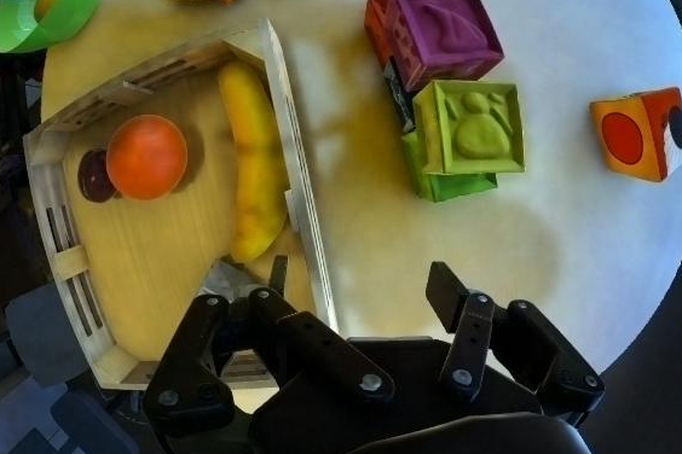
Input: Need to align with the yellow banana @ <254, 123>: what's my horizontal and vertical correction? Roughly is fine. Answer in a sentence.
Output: Lining up the fingers on the yellow banana means moving them 7 centimetres to the left and 8 centimetres up.
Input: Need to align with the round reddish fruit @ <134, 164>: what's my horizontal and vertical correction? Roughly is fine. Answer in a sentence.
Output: The planar move that aligns the end effector with the round reddish fruit @ <134, 164> is 16 centimetres to the left and 6 centimetres up.
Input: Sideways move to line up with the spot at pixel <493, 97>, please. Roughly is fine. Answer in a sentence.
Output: The left/right displacement of the spot at pixel <493, 97> relative to the tool tip is 8 centimetres to the right.
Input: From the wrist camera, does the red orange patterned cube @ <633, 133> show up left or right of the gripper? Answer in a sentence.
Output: The red orange patterned cube @ <633, 133> lies to the gripper's right.
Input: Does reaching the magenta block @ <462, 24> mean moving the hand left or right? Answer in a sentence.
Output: Relative to my fingers, the magenta block @ <462, 24> is on my right.
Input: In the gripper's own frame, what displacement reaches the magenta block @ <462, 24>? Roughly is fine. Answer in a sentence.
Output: Using the gripper's own axes, the move from the fingertips to the magenta block @ <462, 24> is 6 centimetres to the right, 14 centimetres up and 2 centimetres forward.
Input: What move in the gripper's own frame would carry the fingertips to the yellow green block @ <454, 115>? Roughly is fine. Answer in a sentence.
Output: To land the fingertips on the yellow green block @ <454, 115>, translate the gripper 5 centimetres to the right, 9 centimetres up and 1 centimetre forward.
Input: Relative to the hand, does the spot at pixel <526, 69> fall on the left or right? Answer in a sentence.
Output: From the hand's current position, the spot at pixel <526, 69> is to the right.
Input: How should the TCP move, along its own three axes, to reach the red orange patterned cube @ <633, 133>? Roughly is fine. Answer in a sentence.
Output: The hand-frame displacement from the fingertips to the red orange patterned cube @ <633, 133> is 26 centimetres to the right, 12 centimetres up and 4 centimetres forward.
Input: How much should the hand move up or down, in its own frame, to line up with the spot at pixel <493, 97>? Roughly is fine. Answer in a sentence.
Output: For the arm to point straight at the spot at pixel <493, 97>, its up/down shift in the end effector's frame is 10 centimetres up.
